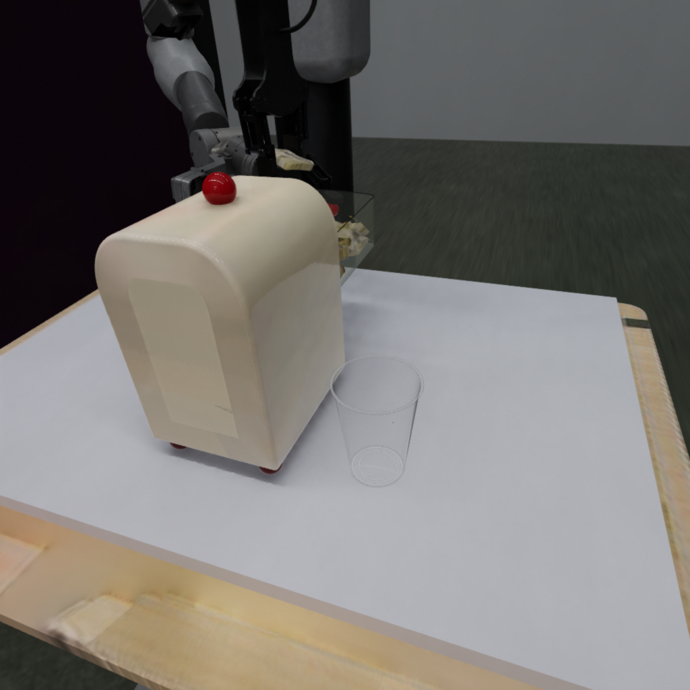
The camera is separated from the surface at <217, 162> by 63.0 cm.
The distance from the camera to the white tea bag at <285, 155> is 47.7 cm.
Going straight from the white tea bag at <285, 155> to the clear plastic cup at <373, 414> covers 28.5 cm.
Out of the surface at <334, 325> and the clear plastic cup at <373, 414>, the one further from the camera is the surface at <334, 325>.
